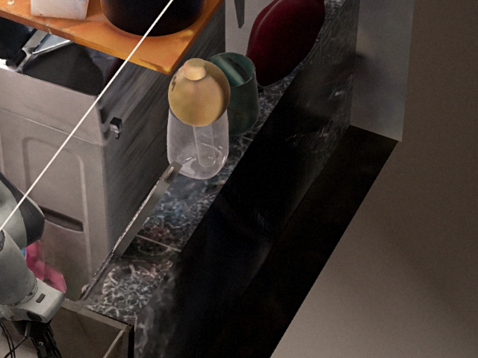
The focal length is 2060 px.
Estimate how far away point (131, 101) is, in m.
4.431
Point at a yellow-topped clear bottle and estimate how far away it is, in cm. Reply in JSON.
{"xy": [215, 88], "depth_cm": 410.2}
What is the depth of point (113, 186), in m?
4.490
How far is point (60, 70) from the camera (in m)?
4.306
